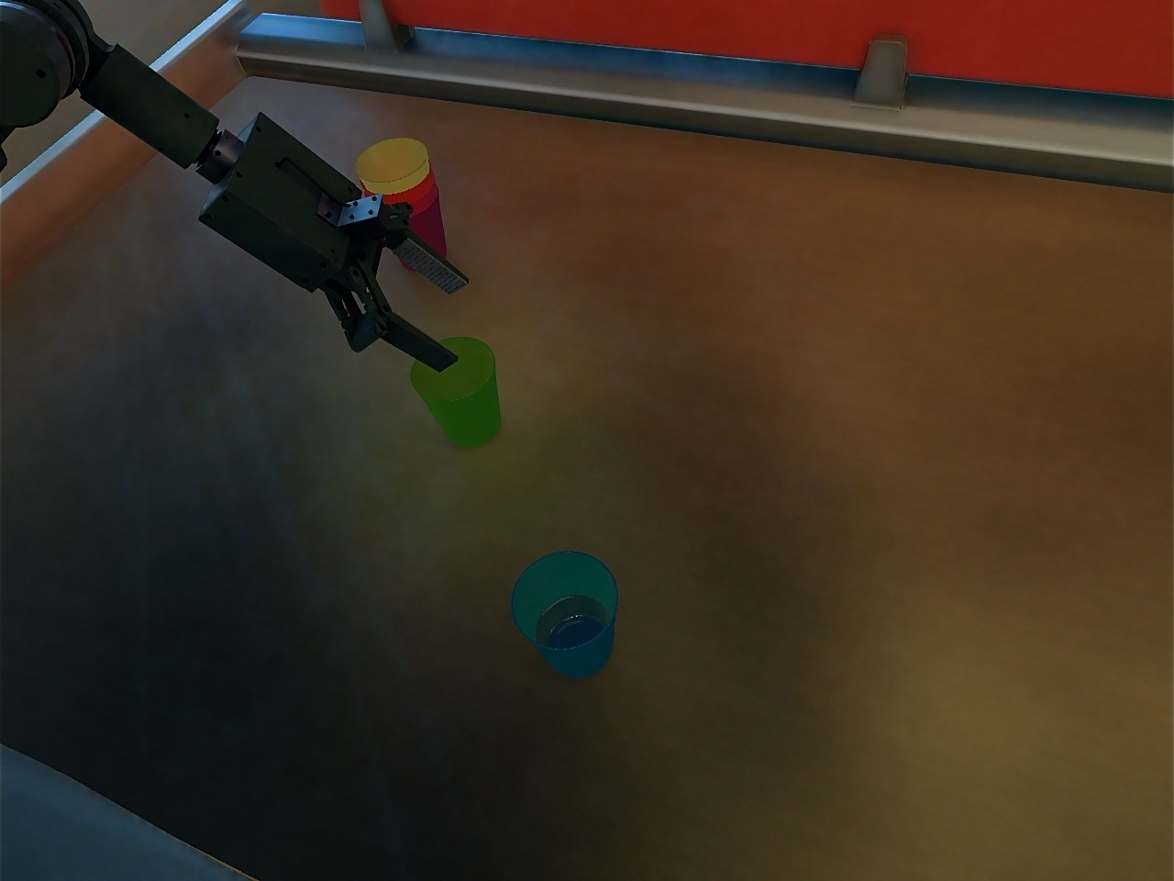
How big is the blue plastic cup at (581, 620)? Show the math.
Actual span ≈ 9.1 cm
Opposite edges: (532, 563), (610, 653)
Span in pixels = √((610 − 532)² + (653 − 563)²) = 119 px
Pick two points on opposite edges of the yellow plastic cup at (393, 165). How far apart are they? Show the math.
Actual span ≈ 7.5 cm
Opposite edges: (359, 177), (428, 154)
Span in pixels = √((428 − 359)² + (177 − 154)²) = 73 px
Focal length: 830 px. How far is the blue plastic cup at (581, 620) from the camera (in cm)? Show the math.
Depth = focal length × actual span ÷ span in pixels = 830 × 9.1 ÷ 119 = 63.5 cm
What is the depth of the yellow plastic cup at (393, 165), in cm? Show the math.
Depth = focal length × actual span ÷ span in pixels = 830 × 7.5 ÷ 73 = 85.3 cm
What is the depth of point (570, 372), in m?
0.834
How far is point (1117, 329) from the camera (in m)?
0.786
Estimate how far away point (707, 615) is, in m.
0.661
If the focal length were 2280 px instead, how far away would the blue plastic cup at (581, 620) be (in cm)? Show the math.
Depth = focal length × actual span ÷ span in pixels = 2280 × 9.1 ÷ 119 = 174.4 cm
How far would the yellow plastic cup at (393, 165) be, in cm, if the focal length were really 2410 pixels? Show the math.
Depth = focal length × actual span ÷ span in pixels = 2410 × 7.5 ÷ 73 = 247.6 cm
